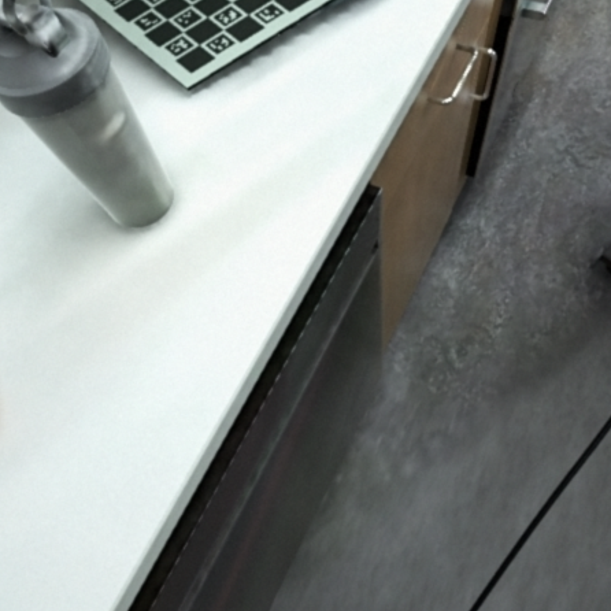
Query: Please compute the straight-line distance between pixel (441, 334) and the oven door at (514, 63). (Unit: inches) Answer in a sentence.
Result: They're about 25.5 inches apart.
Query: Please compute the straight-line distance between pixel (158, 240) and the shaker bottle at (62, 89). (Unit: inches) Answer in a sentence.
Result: They're about 7.3 inches apart.
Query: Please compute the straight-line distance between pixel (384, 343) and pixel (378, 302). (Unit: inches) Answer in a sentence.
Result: They're about 15.0 inches apart.
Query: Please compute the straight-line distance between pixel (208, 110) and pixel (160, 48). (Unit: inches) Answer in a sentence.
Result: They're about 3.8 inches apart.
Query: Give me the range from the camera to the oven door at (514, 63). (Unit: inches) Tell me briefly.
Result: Roughly 46.3 inches.
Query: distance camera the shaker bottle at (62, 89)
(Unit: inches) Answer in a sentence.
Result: The depth is 14.2 inches.
